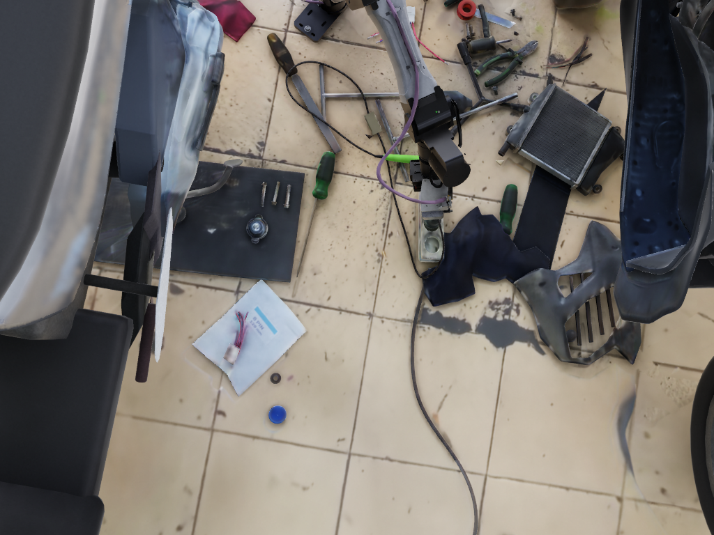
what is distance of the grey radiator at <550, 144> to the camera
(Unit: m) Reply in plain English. The z-distance from the camera to the grey radiator at <550, 144> is 1.61m.
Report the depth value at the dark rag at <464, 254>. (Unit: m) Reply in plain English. The camera sees the dark rag at <464, 254> at a depth of 1.57m.
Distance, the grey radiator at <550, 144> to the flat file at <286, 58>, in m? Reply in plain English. The estimated distance from the flat file at <286, 58> to the grey radiator at <550, 144> is 0.61m.
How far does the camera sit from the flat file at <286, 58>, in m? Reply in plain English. The flat file at <286, 58> is at a depth of 1.62m.
